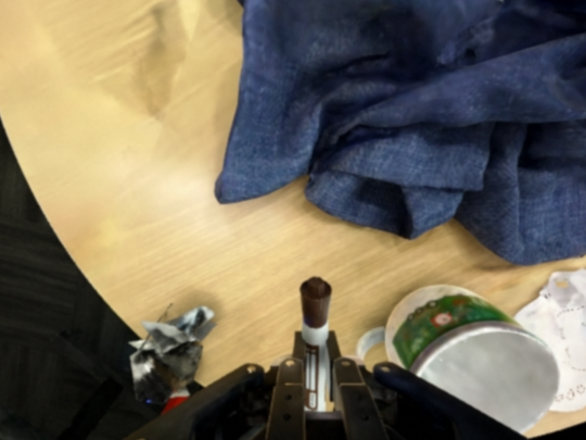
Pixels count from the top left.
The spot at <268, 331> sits 11.1 inches from the camera.
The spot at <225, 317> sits 10.9 inches from the camera.
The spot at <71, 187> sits 9.4 inches from the camera.
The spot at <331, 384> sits 5.1 inches from the camera.
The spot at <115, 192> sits 9.4 inches from the camera.
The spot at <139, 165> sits 9.1 inches from the camera.
